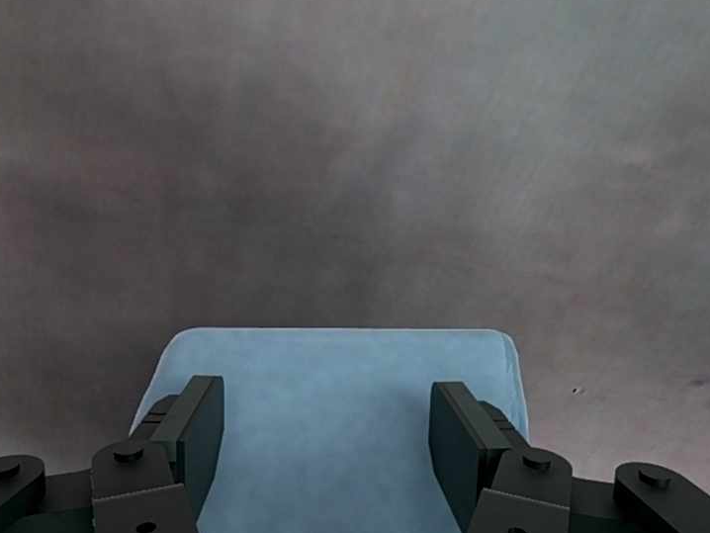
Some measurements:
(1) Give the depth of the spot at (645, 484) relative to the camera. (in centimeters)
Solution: 10.3 cm
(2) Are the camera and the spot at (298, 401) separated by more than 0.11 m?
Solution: yes
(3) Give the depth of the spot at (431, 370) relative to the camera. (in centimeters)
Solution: 17.2 cm
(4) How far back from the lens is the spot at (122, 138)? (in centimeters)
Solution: 20.9 cm
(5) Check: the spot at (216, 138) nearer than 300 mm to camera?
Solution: yes
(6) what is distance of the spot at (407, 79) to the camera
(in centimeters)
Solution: 19.8 cm
